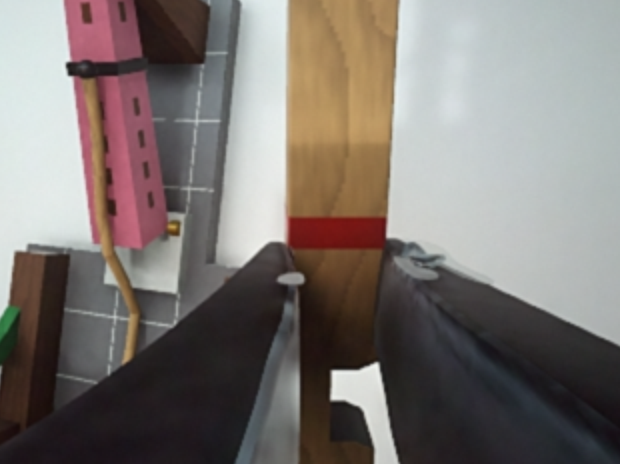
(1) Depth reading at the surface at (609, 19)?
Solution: 8.7 inches
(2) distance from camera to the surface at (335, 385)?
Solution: 9.4 inches
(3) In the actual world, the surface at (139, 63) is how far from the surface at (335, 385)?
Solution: 6.2 inches
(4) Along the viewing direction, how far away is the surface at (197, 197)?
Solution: 9.6 inches
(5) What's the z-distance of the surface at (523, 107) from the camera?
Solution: 9.0 inches
